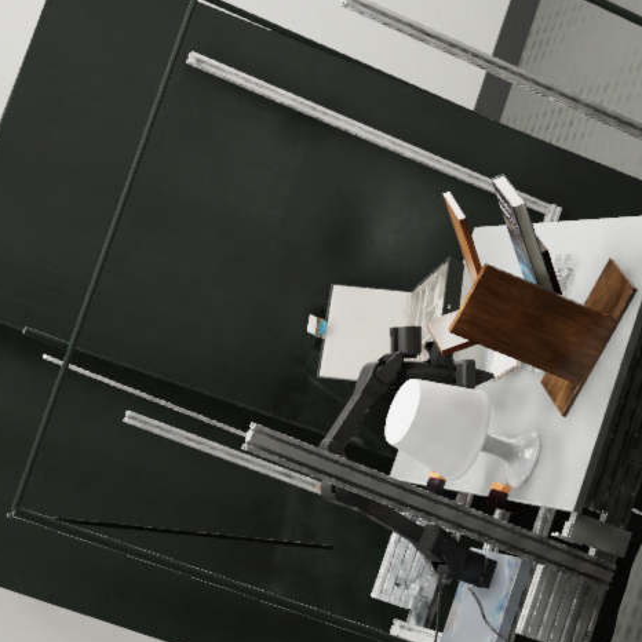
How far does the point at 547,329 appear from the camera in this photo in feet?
14.56

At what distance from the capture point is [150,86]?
509.6 cm

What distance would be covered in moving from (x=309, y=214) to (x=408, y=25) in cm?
103.6

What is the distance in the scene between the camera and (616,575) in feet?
18.69

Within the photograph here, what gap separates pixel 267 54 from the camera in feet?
16.98

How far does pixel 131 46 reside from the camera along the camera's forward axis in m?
5.08

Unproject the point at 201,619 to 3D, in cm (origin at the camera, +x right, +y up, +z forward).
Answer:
(-27.8, -69.6, 533.6)

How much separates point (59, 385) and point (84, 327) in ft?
4.13

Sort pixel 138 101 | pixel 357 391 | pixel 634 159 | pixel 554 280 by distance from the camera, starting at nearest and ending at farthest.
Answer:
pixel 554 280 → pixel 357 391 → pixel 138 101 → pixel 634 159

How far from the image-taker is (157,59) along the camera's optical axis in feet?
16.73

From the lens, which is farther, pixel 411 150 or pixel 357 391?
pixel 411 150

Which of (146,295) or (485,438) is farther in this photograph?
(146,295)

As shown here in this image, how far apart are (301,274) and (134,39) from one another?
0.65 m

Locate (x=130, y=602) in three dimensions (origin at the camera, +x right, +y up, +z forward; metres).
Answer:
(-0.440, -0.649, 5.274)

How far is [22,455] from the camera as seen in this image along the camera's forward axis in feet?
16.96

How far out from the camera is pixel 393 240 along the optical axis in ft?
17.34

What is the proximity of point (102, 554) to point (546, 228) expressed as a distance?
1.27m
